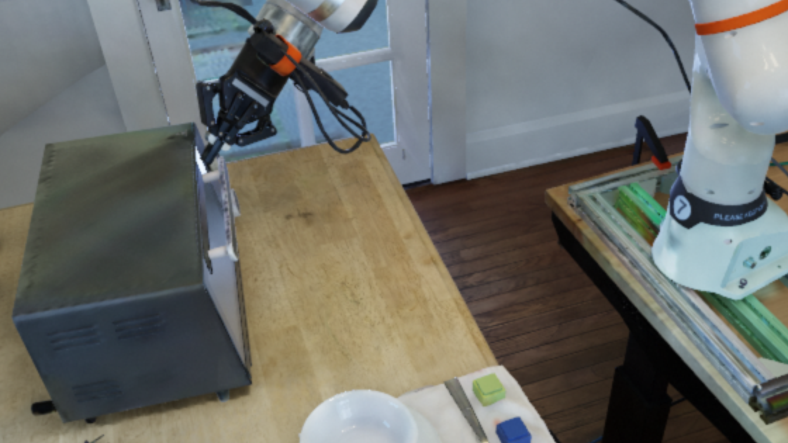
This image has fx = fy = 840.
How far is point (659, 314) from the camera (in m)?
1.24
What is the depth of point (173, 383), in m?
1.03
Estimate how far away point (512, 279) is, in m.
2.57
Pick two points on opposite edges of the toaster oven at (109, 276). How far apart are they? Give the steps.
Actual size ≈ 24.6 cm
Opposite edges: (16, 291), (238, 257)
Size in the image = √((238 - 16)² + (291 - 257)²) = 225 px
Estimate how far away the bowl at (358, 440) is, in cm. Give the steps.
Actual size ≈ 13.7 cm
Opposite edges: (299, 438), (417, 438)
Size in the image = 417 - 299 = 118 px
Depth = focal length · actual size / size in the image = 840 · 13.7 / 118 = 97.5 cm
